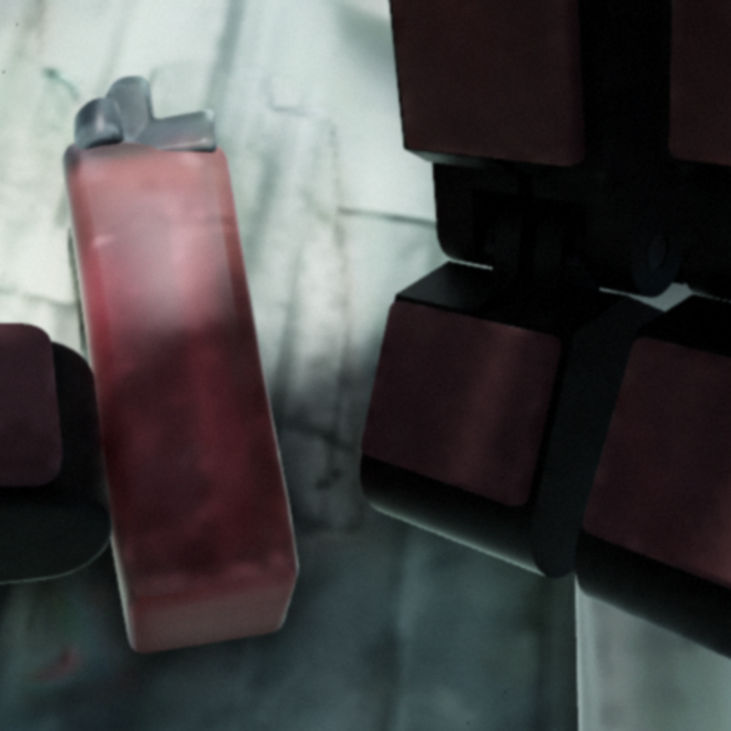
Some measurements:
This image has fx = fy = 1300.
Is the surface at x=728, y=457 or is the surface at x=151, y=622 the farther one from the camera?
The surface at x=151, y=622 is the more distant one.
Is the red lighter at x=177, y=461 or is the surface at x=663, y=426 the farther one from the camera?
The red lighter at x=177, y=461 is the more distant one.
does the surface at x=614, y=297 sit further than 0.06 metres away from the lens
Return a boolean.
true
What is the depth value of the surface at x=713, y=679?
Estimated at 0.147 metres.
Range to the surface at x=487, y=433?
It's about 0.143 metres away.
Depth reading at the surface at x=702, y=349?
About 0.130 metres from the camera.
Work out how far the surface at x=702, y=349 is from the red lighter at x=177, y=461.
roughly 0.062 metres
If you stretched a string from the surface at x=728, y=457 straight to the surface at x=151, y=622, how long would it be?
That's roughly 0.068 metres.
